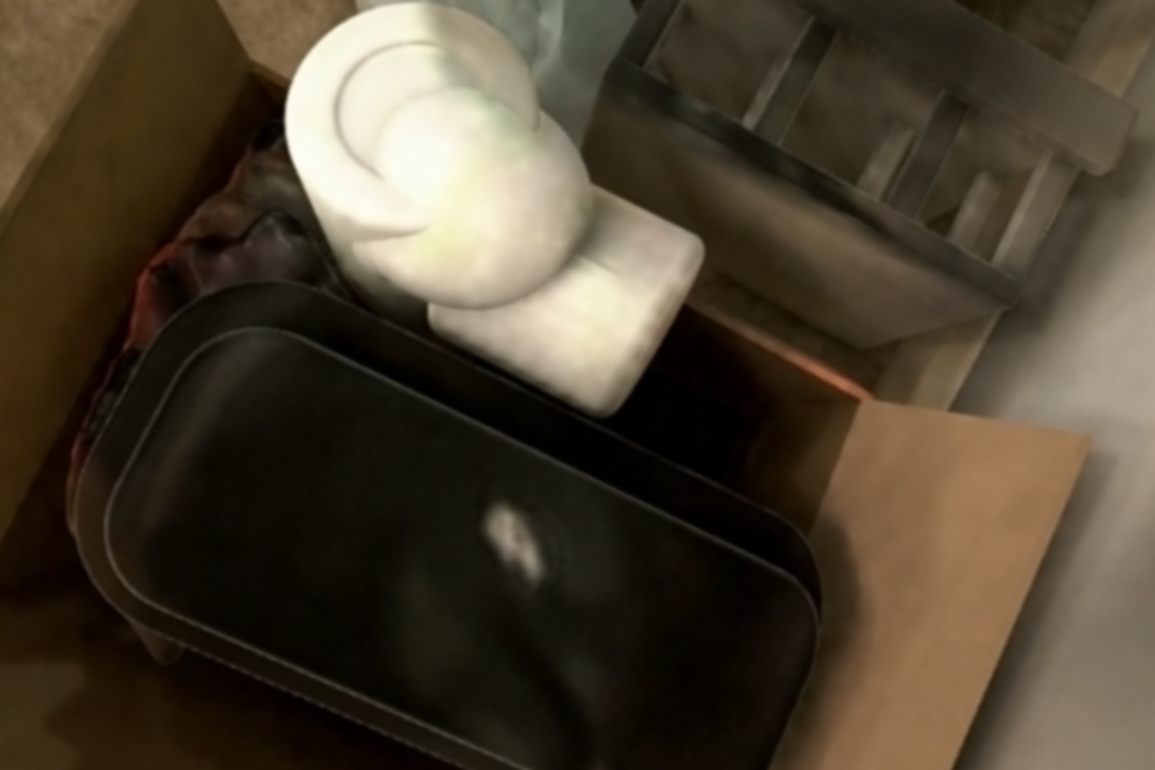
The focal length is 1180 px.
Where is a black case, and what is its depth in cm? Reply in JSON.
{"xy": [391, 529], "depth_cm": 31.5}
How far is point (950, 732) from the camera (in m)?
0.316
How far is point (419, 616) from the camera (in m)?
0.315
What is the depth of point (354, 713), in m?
0.340
